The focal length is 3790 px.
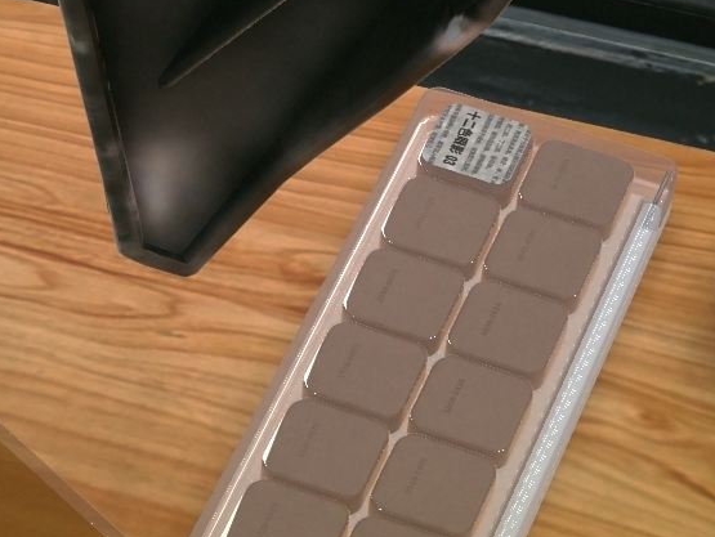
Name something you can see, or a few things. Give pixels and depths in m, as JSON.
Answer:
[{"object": "brown eyeshadow palette", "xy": [505, 205], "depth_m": 0.725}]

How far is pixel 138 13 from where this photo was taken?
52.0cm

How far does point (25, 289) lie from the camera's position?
71.7 centimetres

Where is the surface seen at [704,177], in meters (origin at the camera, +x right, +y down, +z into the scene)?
(0.069, -0.018, 0.752)

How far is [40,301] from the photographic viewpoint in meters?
0.715

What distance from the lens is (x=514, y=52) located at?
31.12 inches

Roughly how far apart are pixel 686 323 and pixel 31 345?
4.92 inches

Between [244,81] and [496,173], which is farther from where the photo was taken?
[496,173]

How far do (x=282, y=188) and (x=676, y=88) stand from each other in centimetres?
9.6

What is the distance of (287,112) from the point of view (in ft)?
1.760

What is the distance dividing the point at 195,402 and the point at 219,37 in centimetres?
19.2

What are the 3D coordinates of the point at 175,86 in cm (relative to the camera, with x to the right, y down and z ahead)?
(-2.5, -2.5, 53.0)

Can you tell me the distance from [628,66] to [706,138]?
2.5 centimetres

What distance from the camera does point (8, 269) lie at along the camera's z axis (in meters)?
0.720

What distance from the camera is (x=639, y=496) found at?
0.694 meters

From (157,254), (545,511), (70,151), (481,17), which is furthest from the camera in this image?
(70,151)

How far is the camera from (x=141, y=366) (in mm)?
706

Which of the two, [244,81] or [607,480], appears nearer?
[244,81]
